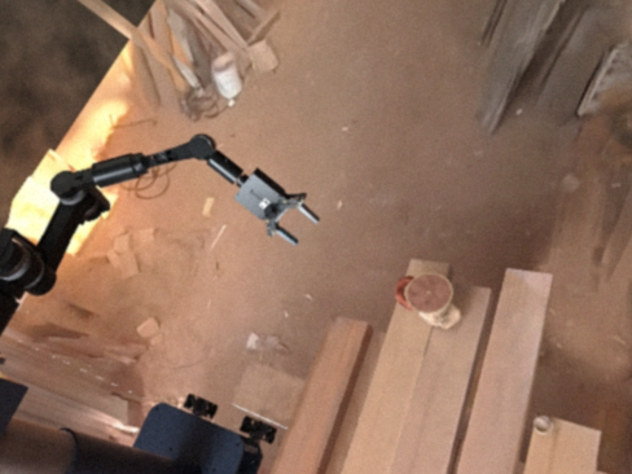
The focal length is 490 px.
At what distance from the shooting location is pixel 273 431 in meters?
1.884

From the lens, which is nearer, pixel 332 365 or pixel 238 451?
pixel 332 365

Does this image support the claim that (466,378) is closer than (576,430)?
No

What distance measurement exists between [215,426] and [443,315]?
107.8cm

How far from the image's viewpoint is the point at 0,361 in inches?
41.49

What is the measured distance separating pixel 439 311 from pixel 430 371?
5.65 inches

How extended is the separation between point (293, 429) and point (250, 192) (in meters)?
0.570

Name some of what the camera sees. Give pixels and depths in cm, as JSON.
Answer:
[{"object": "wooden plank", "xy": [307, 444], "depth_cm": 104.9}]

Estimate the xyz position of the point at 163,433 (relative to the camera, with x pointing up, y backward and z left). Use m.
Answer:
(-0.763, -1.848, 0.592)

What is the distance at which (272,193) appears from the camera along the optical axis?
1228 mm

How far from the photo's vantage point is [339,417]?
108.1 centimetres

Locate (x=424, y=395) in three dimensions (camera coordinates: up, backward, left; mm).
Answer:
(-343, -1071, -232)

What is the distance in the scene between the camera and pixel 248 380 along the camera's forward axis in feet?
4.247

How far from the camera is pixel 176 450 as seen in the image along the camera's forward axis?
1.788m

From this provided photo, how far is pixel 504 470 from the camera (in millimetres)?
943

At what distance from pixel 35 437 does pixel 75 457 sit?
0.441 ft

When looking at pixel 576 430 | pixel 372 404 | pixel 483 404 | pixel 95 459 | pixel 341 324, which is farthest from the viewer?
pixel 95 459

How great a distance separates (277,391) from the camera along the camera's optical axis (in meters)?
1.246
